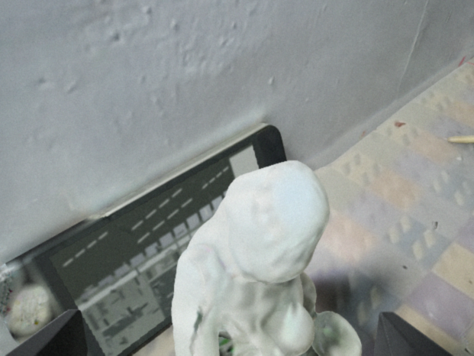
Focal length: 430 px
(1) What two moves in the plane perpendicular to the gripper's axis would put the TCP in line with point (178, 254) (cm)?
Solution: The in-plane displacement from the gripper axis to point (178, 254) amounts to 2.5 centimeters left and 5.0 centimeters down.
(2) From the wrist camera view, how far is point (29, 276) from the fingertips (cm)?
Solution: Estimated at 10.5 centimeters.
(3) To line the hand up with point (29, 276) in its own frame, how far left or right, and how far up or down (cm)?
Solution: The gripper should go 7.9 centimeters left and 3.5 centimeters down.
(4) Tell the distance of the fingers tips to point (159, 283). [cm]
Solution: The fingertips are 11.4 centimeters from point (159, 283).
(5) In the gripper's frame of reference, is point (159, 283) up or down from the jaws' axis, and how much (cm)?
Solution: You'd move 6.1 centimeters down.
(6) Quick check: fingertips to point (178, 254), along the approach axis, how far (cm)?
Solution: It's 9.9 centimeters.
